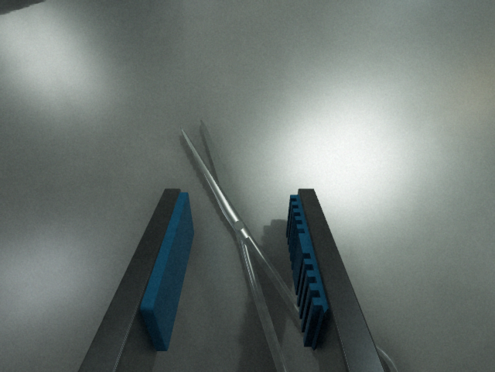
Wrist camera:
**Right or left: which way to slide the gripper toward the spot at pixel <209, 137>?**
left

**Tell me whether the jaws would still fall short of the spot at pixel <209, 137> once pushed 3 inches along their axis.**
nope

**Check: the spot at pixel <210, 179> lies to the left of the end effector?**
yep

**How far must the arm move sideways so the gripper is aligned with the slender steel scissors at pixel <222, 198>?**
0.3 inches left

**How far are the fingers' ends from the spot at pixel <209, 145>?**
1.5 inches

